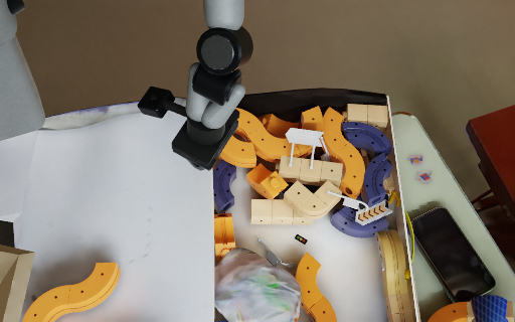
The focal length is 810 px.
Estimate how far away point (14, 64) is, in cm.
119.3
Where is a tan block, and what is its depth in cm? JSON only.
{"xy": [375, 119], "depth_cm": 142.7}
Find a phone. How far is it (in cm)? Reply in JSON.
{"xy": [452, 266], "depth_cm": 136.5}
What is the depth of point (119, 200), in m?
1.363
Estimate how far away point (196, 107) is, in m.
1.157
